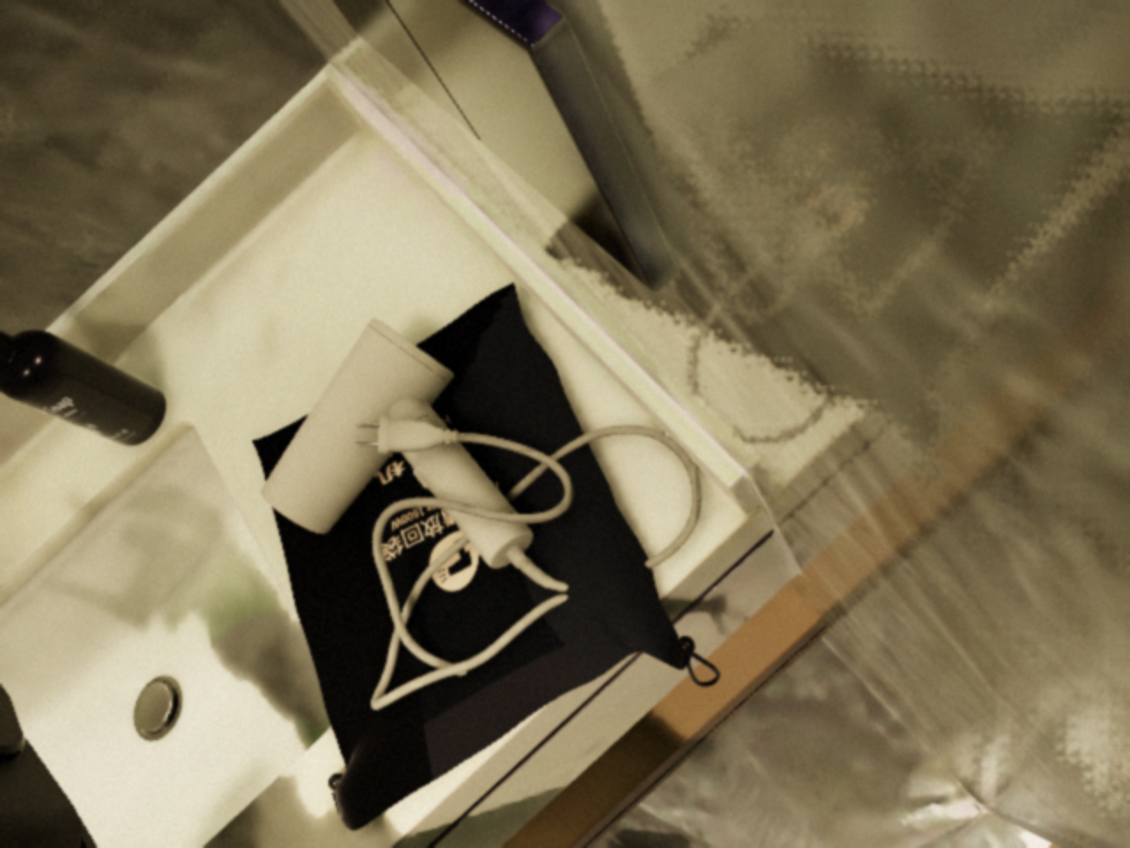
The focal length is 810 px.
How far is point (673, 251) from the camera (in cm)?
21.5
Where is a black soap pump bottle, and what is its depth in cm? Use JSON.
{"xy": [66, 371], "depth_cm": 64.2}
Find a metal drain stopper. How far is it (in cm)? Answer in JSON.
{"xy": [163, 695], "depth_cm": 82.1}
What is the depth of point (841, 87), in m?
0.09
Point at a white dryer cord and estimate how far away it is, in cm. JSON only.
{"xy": [392, 437], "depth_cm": 53.7}
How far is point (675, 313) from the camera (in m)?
0.28
